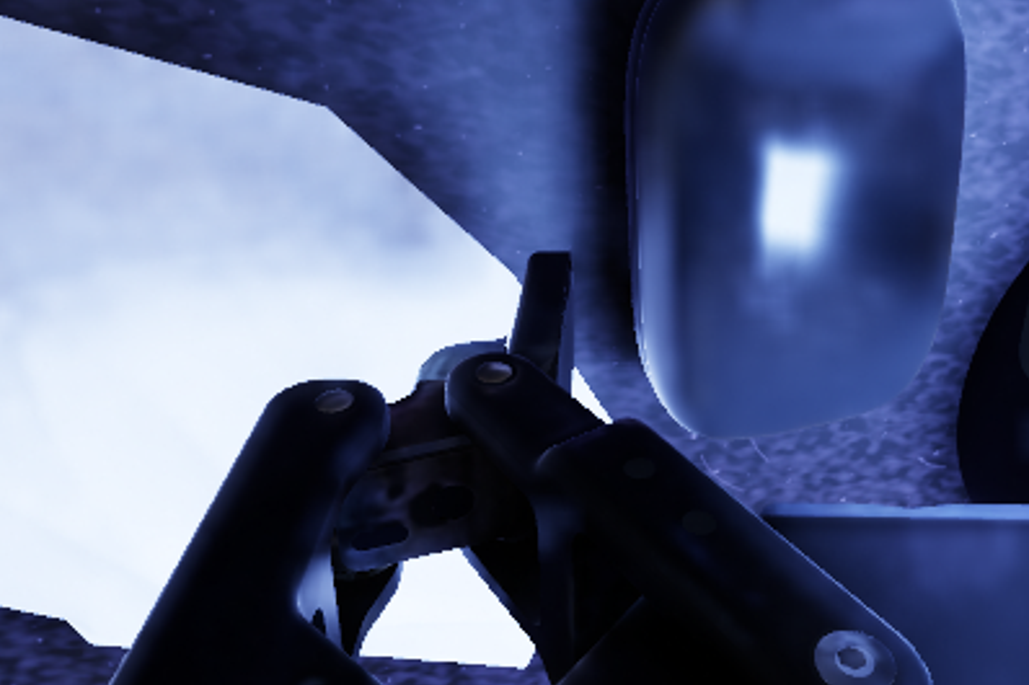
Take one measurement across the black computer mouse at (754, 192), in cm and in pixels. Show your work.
Real span ≈ 5.8 cm
Edge pixels: (628, 192), (958, 192)
Span in the image = 958 - 628 = 330 px
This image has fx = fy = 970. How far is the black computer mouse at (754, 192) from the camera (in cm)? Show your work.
Depth = focal length × real span / span in the image = 970 × 5.8 / 330 = 17.0 cm
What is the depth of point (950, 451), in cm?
23.6
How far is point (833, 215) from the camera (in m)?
0.16
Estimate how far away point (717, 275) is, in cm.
16.1
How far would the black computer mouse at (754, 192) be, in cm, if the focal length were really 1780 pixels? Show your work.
Depth = focal length × real span / span in the image = 1780 × 5.8 / 330 = 31.3 cm
